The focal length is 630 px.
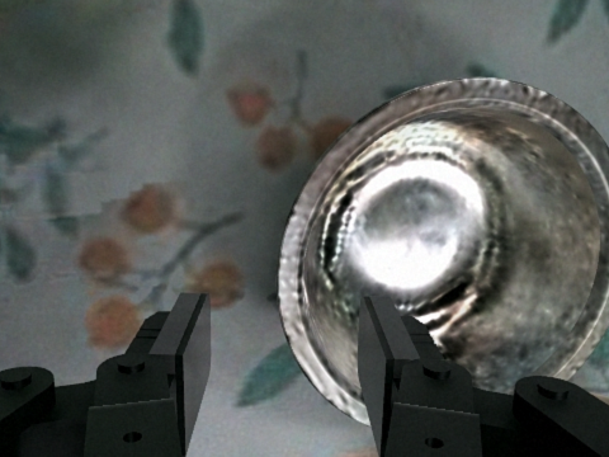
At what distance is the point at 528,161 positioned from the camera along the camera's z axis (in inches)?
9.74

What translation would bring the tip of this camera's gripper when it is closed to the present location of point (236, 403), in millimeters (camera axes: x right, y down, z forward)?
(-25, 49, 123)

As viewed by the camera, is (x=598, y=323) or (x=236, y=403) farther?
(x=236, y=403)

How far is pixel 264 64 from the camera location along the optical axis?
0.241 metres

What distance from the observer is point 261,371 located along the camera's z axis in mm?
274

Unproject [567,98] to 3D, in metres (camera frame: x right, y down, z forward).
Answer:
(0.112, -0.055, 0.272)

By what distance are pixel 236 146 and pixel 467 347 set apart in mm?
126

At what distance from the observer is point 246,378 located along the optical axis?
0.274m

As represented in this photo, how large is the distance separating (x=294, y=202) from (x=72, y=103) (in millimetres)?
95

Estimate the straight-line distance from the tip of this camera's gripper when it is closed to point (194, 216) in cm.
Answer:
11.0

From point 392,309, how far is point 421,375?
1.31 inches

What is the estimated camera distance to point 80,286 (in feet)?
0.813

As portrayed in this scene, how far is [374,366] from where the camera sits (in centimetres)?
13.3

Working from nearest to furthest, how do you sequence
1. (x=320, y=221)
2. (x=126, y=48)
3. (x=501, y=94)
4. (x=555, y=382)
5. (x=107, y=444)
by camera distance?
(x=107, y=444) < (x=555, y=382) < (x=501, y=94) < (x=126, y=48) < (x=320, y=221)

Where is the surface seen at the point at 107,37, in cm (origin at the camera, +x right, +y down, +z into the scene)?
(-7.2, -6.9, 22.7)

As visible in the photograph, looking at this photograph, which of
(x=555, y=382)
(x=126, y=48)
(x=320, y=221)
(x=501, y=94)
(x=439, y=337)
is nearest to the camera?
(x=555, y=382)

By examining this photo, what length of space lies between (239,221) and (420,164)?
0.253ft

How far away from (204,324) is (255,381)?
13.5cm

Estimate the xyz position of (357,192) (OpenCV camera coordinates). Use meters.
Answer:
(0.021, -0.015, 0.255)

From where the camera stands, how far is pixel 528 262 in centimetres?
26.6

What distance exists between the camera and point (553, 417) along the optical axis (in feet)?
0.329

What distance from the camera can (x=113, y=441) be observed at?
81 mm

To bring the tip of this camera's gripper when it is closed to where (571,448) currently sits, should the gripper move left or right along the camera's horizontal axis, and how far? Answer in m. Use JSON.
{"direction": "right", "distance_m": 0.045}

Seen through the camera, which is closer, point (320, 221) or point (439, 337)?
point (320, 221)

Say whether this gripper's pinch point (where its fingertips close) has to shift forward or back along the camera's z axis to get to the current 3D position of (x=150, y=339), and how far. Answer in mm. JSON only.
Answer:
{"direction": "back", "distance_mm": 18}

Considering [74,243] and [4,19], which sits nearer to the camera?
[4,19]

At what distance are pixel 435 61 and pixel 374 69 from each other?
2.6 cm
